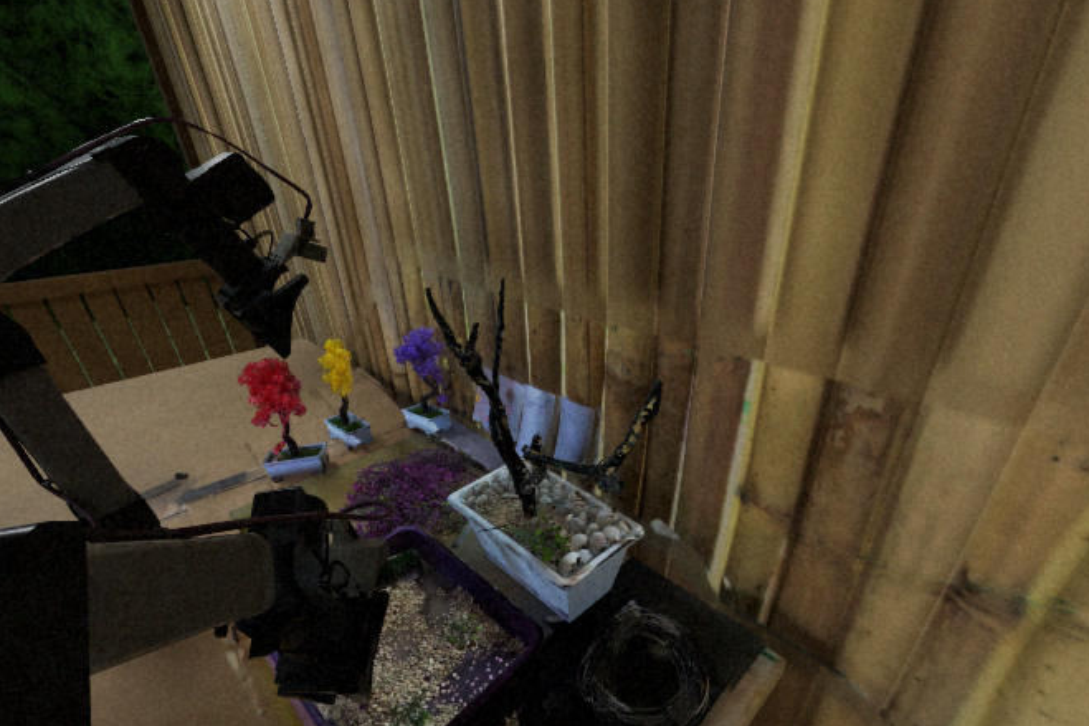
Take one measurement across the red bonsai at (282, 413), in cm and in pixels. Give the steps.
Actual span: about 22.3 cm
Opposite edges: (264, 358), (301, 472)
Span in the image = sqrt((301 - 264)^2 + (472 - 358)^2) = 120 px
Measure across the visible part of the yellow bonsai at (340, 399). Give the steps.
Actual span: about 22.6 cm
Opposite edges: (325, 341), (354, 449)
Span in the image = sqrt((354 - 325)^2 + (449 - 341)^2) = 112 px
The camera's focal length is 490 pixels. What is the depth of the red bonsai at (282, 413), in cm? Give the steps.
Depth = focal length * actual span / span in the image = 490 * 22.3 / 120 = 91.1 cm
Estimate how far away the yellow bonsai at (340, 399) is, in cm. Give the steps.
Depth = focal length * actual span / span in the image = 490 * 22.6 / 112 = 98.9 cm
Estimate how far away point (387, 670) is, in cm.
57.7
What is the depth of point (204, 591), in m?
0.263
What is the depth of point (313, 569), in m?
0.389
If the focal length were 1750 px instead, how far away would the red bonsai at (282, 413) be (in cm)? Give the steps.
Depth = focal length * actual span / span in the image = 1750 * 22.3 / 120 = 325.2 cm
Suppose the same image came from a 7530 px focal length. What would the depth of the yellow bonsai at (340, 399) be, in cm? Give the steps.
Depth = focal length * actual span / span in the image = 7530 * 22.6 / 112 = 1519.4 cm
